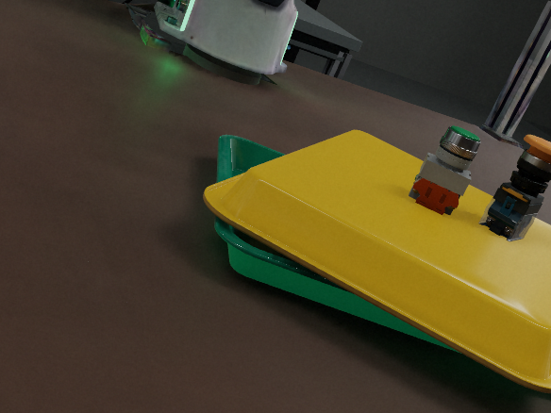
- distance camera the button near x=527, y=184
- 66.1 centimetres
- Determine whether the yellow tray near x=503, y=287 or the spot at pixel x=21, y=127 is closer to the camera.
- The yellow tray near x=503, y=287
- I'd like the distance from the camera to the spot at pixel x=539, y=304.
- 55.3 centimetres
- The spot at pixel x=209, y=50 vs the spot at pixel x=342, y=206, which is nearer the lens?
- The spot at pixel x=342, y=206
